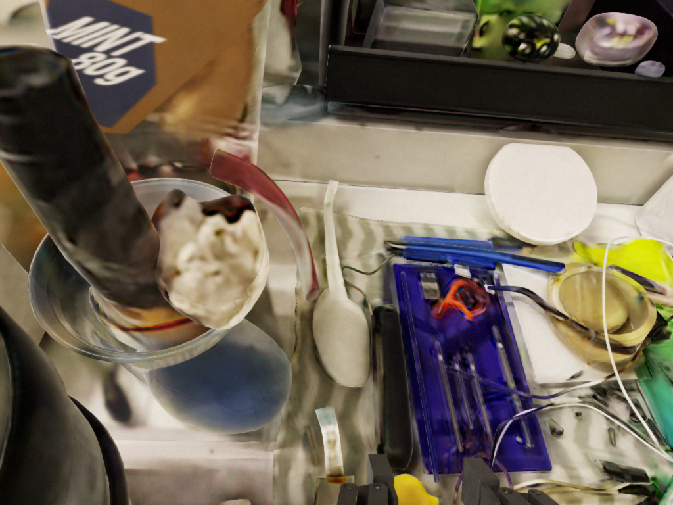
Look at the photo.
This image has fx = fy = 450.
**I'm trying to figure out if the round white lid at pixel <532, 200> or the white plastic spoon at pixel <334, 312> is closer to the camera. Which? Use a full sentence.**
Comparing how far the round white lid at pixel <532, 200> and the white plastic spoon at pixel <334, 312> are from the camera, the nearer is the white plastic spoon.

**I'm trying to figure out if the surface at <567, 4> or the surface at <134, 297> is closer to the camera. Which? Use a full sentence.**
Comparing how far the surface at <567, 4> and the surface at <134, 297> are from the camera, the nearer is the surface at <134, 297>.

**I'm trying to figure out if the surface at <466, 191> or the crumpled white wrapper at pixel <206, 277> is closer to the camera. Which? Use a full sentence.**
Comparing how far the surface at <466, 191> and the crumpled white wrapper at pixel <206, 277> are from the camera, the nearer is the crumpled white wrapper at pixel <206, 277>.

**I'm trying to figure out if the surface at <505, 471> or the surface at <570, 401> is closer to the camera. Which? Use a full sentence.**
Comparing how far the surface at <505, 471> and the surface at <570, 401> are from the camera, the nearer is the surface at <505, 471>.

